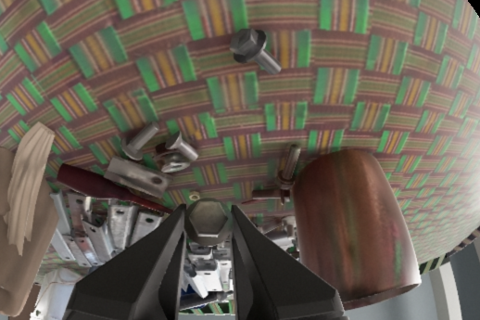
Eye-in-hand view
the grey steel bolt at (138, 142) lateral position vs fingertips (meters; use signs: + is right) = -0.06
fingertip-to-grey bolt at (191, 153) distance (meters) = 0.08
depth to the grey steel bolt at (138, 142) (meters) = 0.16
fingertips to the round copper-coloured container at (335, 204) (meters) = 0.11
